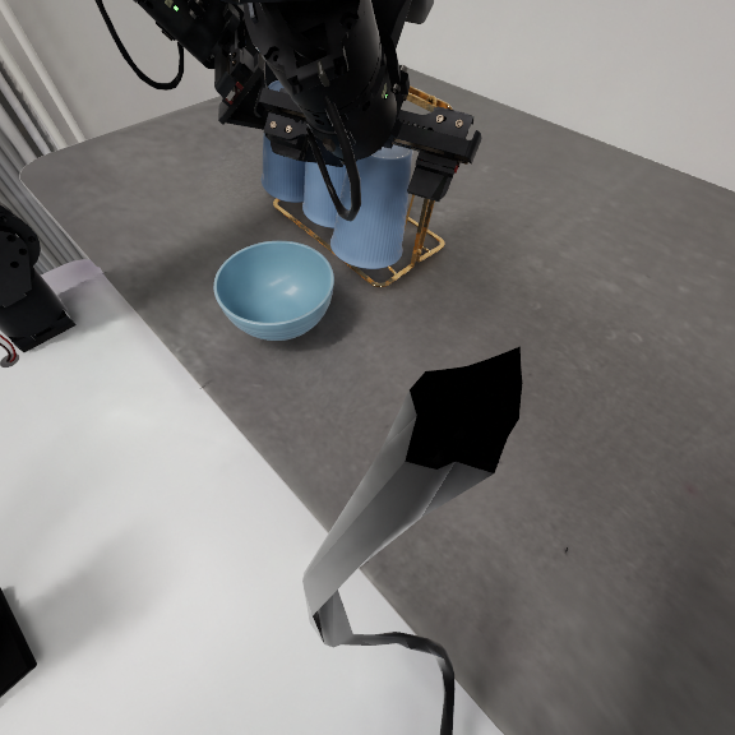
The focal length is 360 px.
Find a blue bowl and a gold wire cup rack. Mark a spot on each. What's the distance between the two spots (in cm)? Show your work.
Blue bowl: at (268, 300), depth ≈ 42.1 cm
Gold wire cup rack: at (421, 227), depth ≈ 41.0 cm
Difference in the image plane ≈ 19.2 cm
Depth difference = 42.1 − 41.0 = 1.1 cm
Straight-line distance = √(difference in the image plane² + depth difference²) = √(19.2² + 1.1²) = 19.2 cm
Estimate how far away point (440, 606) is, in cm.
26.7
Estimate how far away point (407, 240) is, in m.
0.493
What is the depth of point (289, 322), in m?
0.335
